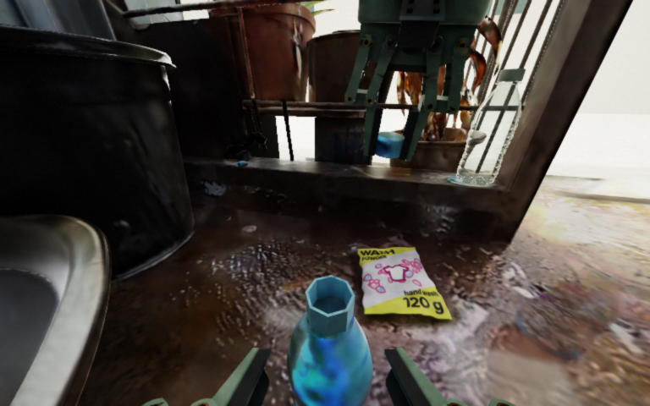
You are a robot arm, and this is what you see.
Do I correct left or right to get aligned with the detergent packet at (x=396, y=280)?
right
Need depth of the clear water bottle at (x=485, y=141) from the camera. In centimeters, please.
34.1
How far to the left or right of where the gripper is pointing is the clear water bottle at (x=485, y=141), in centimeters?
right: 25.5
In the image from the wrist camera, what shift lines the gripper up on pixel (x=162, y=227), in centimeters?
left: 27.5, up: 9.7
